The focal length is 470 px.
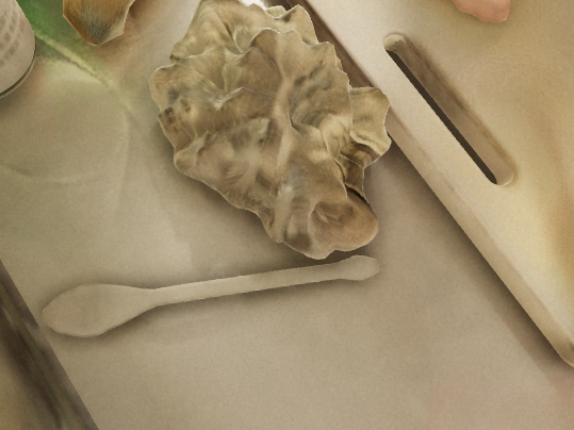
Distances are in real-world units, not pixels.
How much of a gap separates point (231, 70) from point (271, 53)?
0.02 m

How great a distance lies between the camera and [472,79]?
0.798 ft

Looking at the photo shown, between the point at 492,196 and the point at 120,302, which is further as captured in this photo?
the point at 492,196

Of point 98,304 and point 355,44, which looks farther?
point 355,44

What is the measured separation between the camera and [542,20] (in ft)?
0.85

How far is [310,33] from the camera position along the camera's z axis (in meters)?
0.22

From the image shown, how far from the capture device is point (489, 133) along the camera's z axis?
0.23 m

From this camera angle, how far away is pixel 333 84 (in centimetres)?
20.3

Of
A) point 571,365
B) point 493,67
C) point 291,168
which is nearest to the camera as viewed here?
point 291,168

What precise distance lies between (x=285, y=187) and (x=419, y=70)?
0.12 m

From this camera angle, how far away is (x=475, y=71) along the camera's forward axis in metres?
0.24

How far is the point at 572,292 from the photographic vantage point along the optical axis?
216 mm

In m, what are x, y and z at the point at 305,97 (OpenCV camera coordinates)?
(0.008, -0.051, 0.204)

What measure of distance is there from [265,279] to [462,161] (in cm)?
11.3

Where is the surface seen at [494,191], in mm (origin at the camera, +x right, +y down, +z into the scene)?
(101, -12, 226)

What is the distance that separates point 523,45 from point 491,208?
3.89 inches

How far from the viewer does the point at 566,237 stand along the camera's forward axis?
223mm
